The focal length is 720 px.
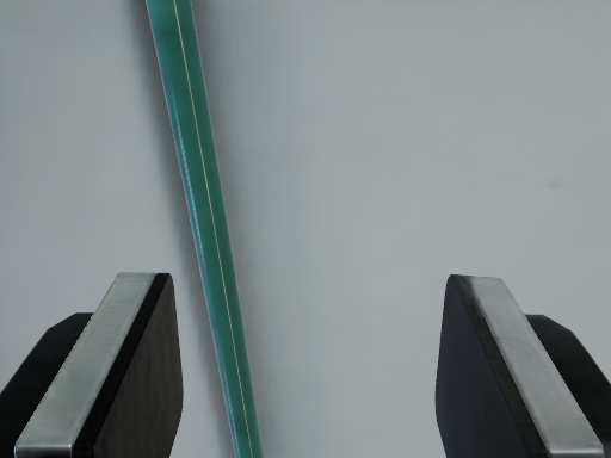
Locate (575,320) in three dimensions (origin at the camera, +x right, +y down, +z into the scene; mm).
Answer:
(77, 26, 205)

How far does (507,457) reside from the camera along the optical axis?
62 mm

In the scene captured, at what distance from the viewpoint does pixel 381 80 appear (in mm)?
160

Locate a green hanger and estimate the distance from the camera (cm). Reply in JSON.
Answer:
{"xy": [177, 68], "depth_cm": 14.6}

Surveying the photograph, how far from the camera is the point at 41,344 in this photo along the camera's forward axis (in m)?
0.080

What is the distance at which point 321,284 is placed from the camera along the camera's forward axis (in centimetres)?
19.5

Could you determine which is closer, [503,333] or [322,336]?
[503,333]

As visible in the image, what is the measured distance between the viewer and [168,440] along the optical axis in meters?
0.088

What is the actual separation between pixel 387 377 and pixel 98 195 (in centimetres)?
10.1

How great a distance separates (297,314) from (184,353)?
36 millimetres

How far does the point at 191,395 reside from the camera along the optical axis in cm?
22.0

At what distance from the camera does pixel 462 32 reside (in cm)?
15.4

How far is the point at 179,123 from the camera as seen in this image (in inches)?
6.07

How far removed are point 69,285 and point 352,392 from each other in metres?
0.090

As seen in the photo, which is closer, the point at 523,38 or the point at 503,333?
the point at 503,333

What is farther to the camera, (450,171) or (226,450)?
(226,450)

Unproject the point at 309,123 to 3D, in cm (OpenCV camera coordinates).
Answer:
(0.1, -2.4, 16.6)

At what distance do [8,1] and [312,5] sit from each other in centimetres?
6.2
